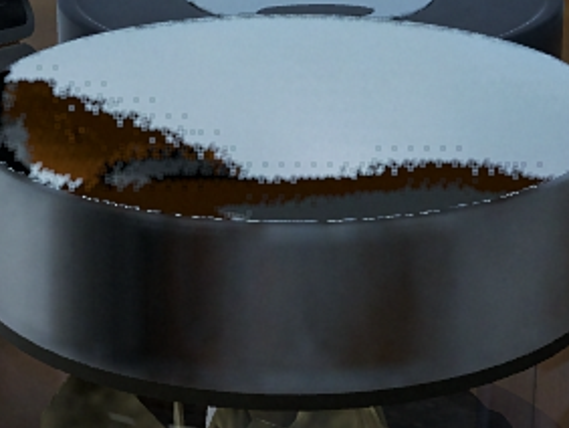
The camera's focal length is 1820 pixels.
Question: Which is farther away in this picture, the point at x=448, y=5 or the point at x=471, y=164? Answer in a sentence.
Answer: The point at x=448, y=5 is further away.

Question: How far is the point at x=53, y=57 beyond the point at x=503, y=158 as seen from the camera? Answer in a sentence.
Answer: Depth difference is 1.4 in.

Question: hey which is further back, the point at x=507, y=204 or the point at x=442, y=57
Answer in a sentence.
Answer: The point at x=442, y=57 is farther.

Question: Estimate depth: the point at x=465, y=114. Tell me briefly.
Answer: Estimated at 8.6 in.

